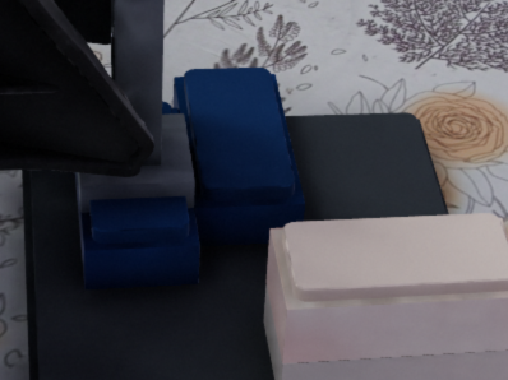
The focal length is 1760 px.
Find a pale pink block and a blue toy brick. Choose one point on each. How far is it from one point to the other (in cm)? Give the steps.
Pale pink block: pixel (405, 267), depth ≈ 45.2 cm
Blue toy brick: pixel (164, 230), depth ≈ 48.4 cm
Offset across the image ≈ 6.7 cm
Depth offset = 48.4 − 45.2 = 3.2 cm
Total distance = √(offset across the image² + depth offset²) = √(6.7² + 3.2²) = 7.4 cm
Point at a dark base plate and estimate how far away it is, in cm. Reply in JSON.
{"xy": [174, 379], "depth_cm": 46.8}
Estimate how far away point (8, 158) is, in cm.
45.0
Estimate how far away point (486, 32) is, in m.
0.633
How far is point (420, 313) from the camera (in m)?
0.451
